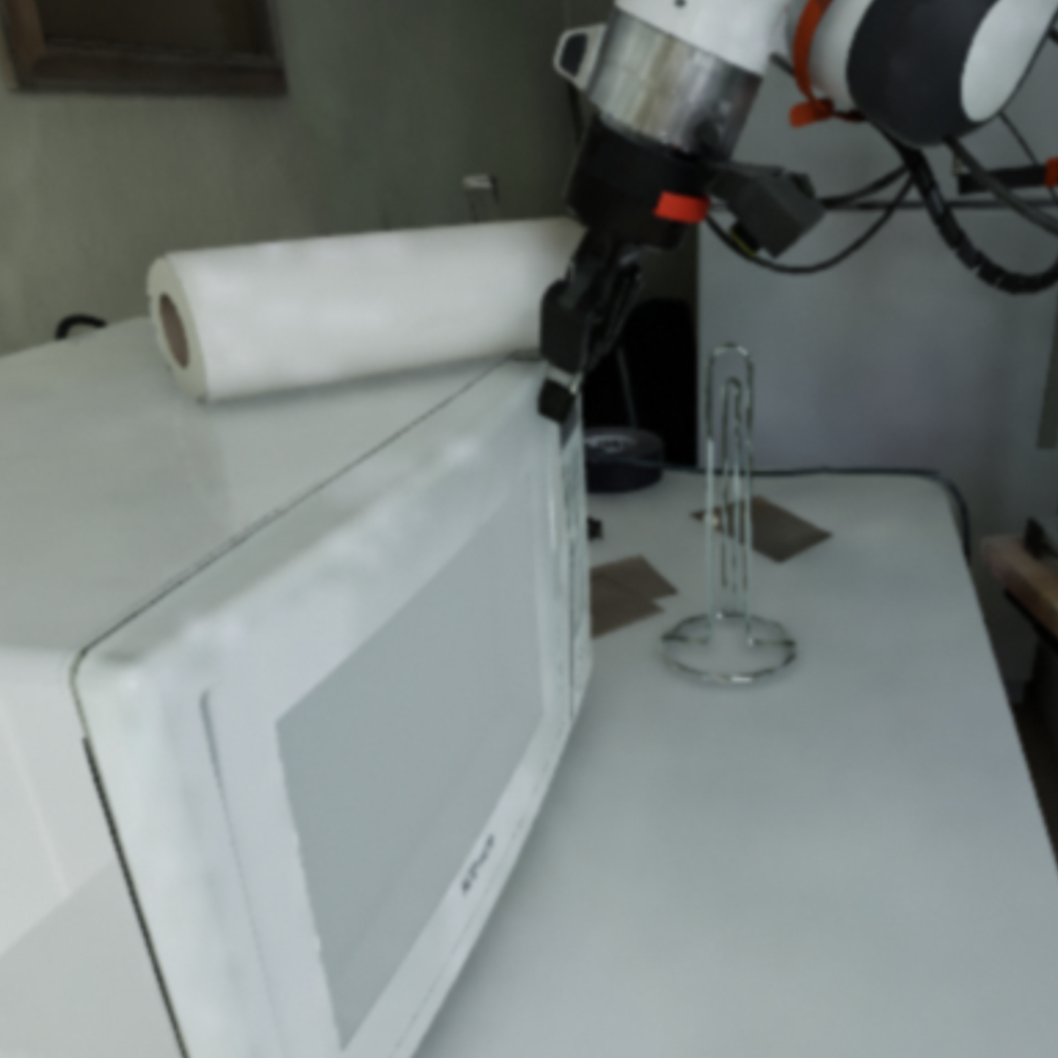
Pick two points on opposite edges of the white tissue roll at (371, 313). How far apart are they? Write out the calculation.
Physical span ~ 8.3 cm
Edge pixels: (364, 234), (378, 374)
Span in pixels = sqrt((378 - 364)**2 + (374 - 234)**2) = 141 px
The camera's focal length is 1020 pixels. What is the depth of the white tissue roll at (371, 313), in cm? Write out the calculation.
Distance from the camera = focal length * physical span / span in pixels = 1020 * 8.3 / 141 = 60.0 cm
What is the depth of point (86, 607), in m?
0.354
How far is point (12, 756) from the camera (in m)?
0.342
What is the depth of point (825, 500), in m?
1.319
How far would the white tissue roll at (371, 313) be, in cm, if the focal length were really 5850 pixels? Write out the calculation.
Distance from the camera = focal length * physical span / span in pixels = 5850 * 8.3 / 141 = 344.4 cm
